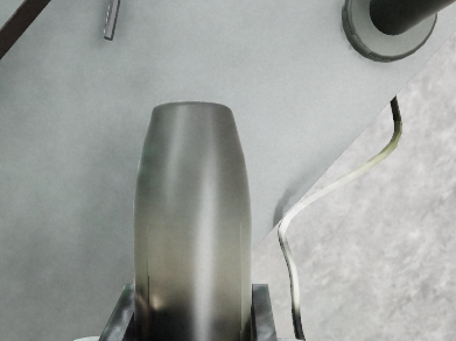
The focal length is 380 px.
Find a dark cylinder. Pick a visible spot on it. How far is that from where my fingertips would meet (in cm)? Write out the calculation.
Where the fingertips would meet: at (197, 304), depth ≈ 14.4 cm
Dark cylinder: at (193, 247), depth ≈ 10.7 cm
Ahead = object depth − fingertip depth = 10.7 − 14.4 = -3.7 cm
Right of the fingertips ≈ 0.2 cm
Down from the fingertips ≈ -2.5 cm
Distance = √(ahead² + right² + down²) = √((-3.7)² + 0.2² + (-2.5)²) = 4.5 cm
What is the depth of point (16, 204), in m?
0.21
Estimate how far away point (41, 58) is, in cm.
19.8
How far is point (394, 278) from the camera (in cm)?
115.5
